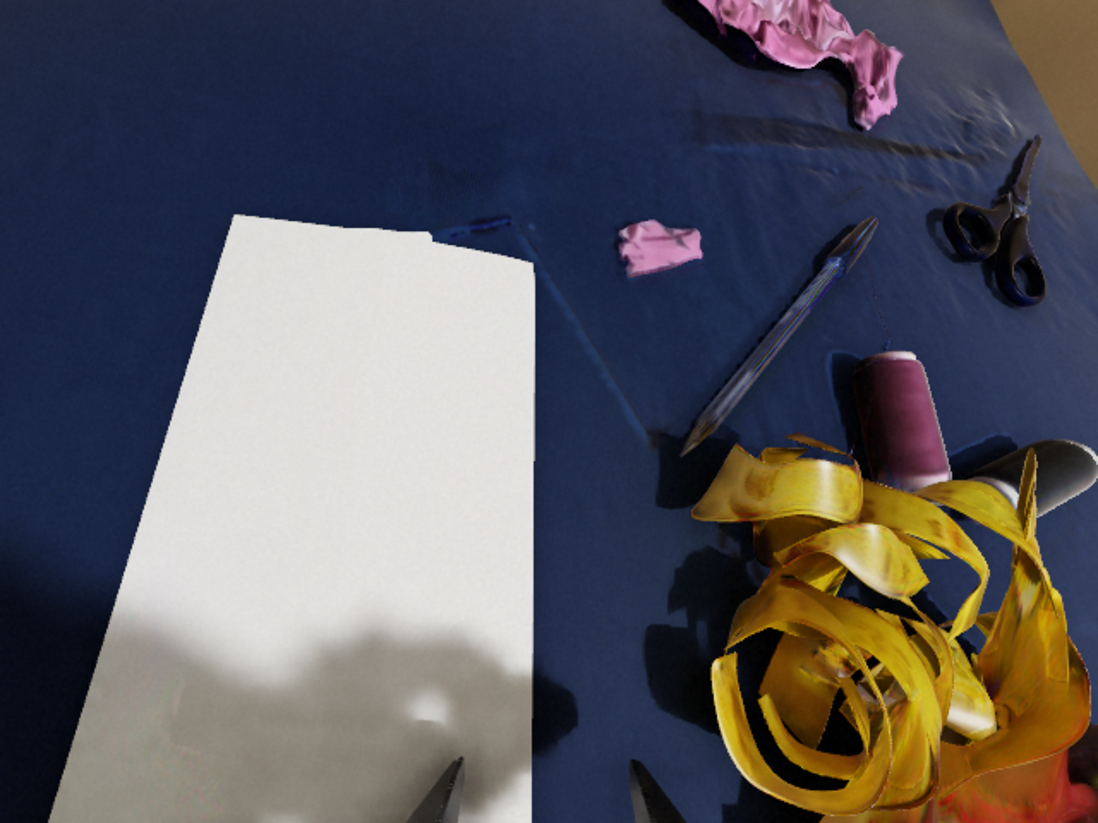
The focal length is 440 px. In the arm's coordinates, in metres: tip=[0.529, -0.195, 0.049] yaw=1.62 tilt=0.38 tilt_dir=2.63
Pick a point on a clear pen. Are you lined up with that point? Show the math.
Clear pen: pixel (717, 405)
Going straight down, the gripper lands at: (534, 743)
Error right in the picture ≈ 0.065 m
Error up in the picture ≈ 0.100 m
Picture right, in the arm's axes = (cos(yaw), sin(yaw)) = (cos(1.62), sin(1.62)) = (-0.049, 0.999)
Picture up, in the arm's axes = (-sin(yaw), cos(yaw)) = (-0.999, -0.049)
Move = error right · picture right + error up · picture up = 0.065 · (-0.049, 0.999) + 0.100 · (-0.999, -0.049) = (-0.103, 0.060) m
Target = tip + move = (0.529, -0.195) + (-0.103, 0.060) = (0.426, -0.135) m
Length of the move = √((-0.103)² + 0.060²) = 0.119 m
Lined up (within 0.02 m)? 0.119 ≥ 0.02, so no
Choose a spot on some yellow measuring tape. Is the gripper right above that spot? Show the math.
Yellow measuring tape: pixel (793, 516)
Going straight down, the gripper lands at: (534, 743)
Error right in the picture ≈ 0.083 m
Error up in the picture ≈ 0.061 m
Picture right, in the arm's axes = (cos(yaw), sin(yaw)) = (cos(1.62), sin(1.62)) = (-0.049, 0.999)
Picture up, in the arm's axes = (-sin(yaw), cos(yaw)) = (-0.999, -0.049)
Move = error right · picture right + error up · picture up = 0.083 · (-0.049, 0.999) + 0.061 · (-0.999, -0.049) = (-0.065, 0.080) m
Target = tip + move = (0.529, -0.195) + (-0.065, 0.080) = (0.464, -0.115) m
Length of the move = √((-0.065)² + 0.080²) = 0.103 m
Lined up (within 0.02 m)? 0.103 ≥ 0.02, so no
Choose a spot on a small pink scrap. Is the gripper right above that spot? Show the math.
Small pink scrap: pixel (647, 247)
Going straight down, the gripper lands at: (534, 743)
Error right in the picture ≈ 0.045 m
Error up in the picture ≈ 0.171 m
Picture right, in the arm's axes = (cos(yaw), sin(yaw)) = (cos(1.62), sin(1.62)) = (-0.049, 0.999)
Picture up, in the arm's axes = (-sin(yaw), cos(yaw)) = (-0.999, -0.049)
Move = error right · picture right + error up · picture up = 0.045 · (-0.049, 0.999) + 0.171 · (-0.999, -0.049) = (-0.173, 0.037) m
Target = tip + move = (0.529, -0.195) + (-0.173, 0.037) = (0.356, -0.158) m
Length of the move = √((-0.173)² + 0.037²) = 0.177 m
Lined up (within 0.02 m)? 0.177 ≥ 0.02, so no
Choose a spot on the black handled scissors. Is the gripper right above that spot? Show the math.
Black handled scissors: pixel (1025, 256)
Going straight down, the gripper lands at: (534, 743)
Error right in the picture ≈ 0.253 m
Error up in the picture ≈ 0.197 m
Picture right, in the arm's axes = (cos(yaw), sin(yaw)) = (cos(1.62), sin(1.62)) = (-0.049, 0.999)
Picture up, in the arm's axes = (-sin(yaw), cos(yaw)) = (-0.999, -0.049)
Move = error right · picture right + error up · picture up = 0.253 · (-0.049, 0.999) + 0.197 · (-0.999, -0.049) = (-0.209, 0.243) m
Target = tip + move = (0.529, -0.195) + (-0.209, 0.243) = (0.320, 0.048) m
Length of the move = √((-0.209)² + 0.243²) = 0.321 m
Lined up (within 0.02 m)? 0.321 ≥ 0.02, so no
